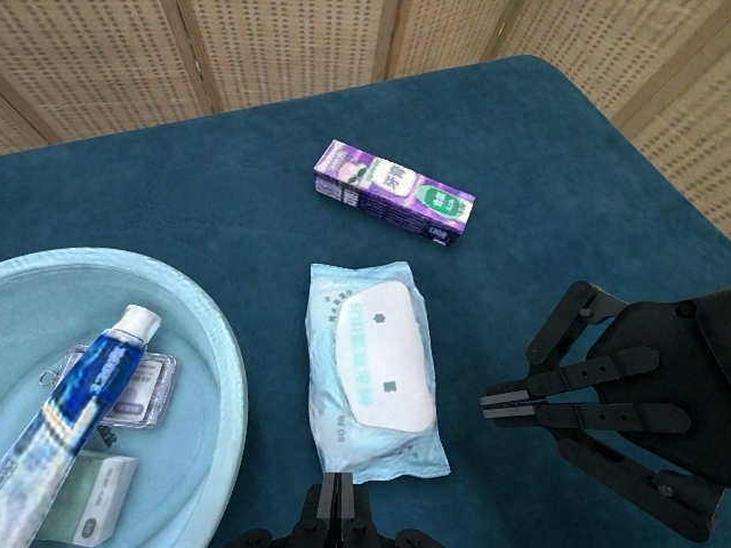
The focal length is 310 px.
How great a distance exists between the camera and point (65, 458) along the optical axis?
0.650 ft

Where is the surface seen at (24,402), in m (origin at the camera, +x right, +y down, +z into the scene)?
(-0.293, 0.110, 0.253)

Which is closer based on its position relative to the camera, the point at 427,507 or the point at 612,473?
the point at 612,473

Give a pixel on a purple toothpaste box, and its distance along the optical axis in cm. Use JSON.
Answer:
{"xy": [423, 206], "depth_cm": 35.3}

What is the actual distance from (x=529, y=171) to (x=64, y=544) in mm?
620

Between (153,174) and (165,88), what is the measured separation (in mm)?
720

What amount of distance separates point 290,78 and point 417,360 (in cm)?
87.1

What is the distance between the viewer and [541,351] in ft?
0.66

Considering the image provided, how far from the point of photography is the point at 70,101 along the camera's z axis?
833 millimetres

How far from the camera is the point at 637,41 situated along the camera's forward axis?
2.391 ft

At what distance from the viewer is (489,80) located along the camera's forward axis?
54.0 cm

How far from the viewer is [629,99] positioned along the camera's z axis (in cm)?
77.8

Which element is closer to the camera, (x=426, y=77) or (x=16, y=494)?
(x=16, y=494)

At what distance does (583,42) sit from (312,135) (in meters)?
0.83

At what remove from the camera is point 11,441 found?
0.24m

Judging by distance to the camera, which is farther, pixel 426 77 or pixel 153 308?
pixel 426 77

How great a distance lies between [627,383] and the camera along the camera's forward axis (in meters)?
0.17

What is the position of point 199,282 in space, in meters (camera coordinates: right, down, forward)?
(-0.178, 0.009, 0.323)
